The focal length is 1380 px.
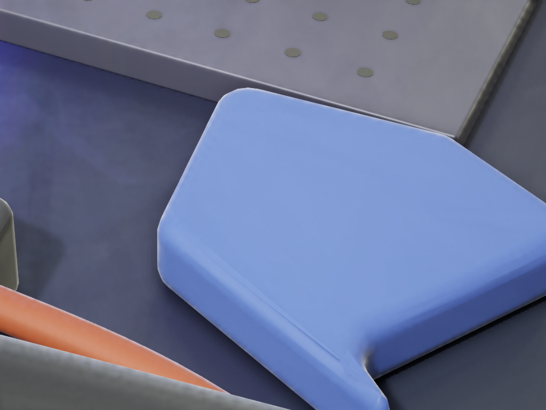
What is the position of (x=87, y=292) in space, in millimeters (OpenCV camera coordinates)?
(-50, 24, 372)

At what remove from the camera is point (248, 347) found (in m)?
0.35

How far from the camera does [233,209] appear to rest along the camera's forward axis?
1.206 ft

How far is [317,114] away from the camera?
404 millimetres

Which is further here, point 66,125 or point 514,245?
point 66,125

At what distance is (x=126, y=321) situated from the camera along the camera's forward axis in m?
0.36

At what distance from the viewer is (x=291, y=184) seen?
0.38 m

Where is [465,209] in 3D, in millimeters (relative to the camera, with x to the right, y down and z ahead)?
(52, 1, 373)

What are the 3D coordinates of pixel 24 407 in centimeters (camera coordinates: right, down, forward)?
(-2.5, 2.0, 13.7)

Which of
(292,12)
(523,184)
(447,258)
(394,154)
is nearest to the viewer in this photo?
(447,258)

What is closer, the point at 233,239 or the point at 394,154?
the point at 233,239

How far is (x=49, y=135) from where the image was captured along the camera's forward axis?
1.398 feet

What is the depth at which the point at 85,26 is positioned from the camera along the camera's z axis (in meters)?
0.45

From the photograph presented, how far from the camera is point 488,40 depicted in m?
0.46

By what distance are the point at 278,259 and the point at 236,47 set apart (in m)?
0.12

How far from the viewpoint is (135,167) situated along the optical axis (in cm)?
41.6

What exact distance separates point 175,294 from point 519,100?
0.484 feet

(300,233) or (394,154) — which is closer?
(300,233)

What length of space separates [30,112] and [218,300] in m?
0.12

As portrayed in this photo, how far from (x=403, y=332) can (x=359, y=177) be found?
0.06m

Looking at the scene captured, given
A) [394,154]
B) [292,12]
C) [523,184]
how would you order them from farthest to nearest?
[292,12], [523,184], [394,154]

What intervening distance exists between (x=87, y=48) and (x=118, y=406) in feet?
1.05

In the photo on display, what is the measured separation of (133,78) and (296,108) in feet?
0.24
